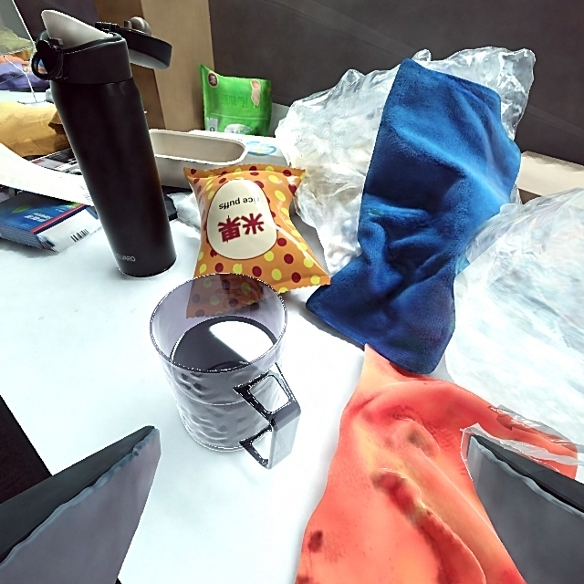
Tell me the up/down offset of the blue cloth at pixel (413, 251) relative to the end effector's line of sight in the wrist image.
You need 4.4 cm up.
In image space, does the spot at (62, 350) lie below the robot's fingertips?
No.
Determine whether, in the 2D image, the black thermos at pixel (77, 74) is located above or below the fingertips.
In the 2D image, the black thermos at pixel (77, 74) is above the fingertips.
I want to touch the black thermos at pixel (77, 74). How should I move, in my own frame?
About 16.0 cm to the left, 17.2 cm up and 17.2 cm forward.
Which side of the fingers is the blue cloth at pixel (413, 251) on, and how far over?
Best guess: 10.4 cm to the right.
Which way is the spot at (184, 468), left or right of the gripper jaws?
From what I can see, left.
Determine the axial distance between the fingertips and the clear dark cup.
11.9 cm in the pointing direction.
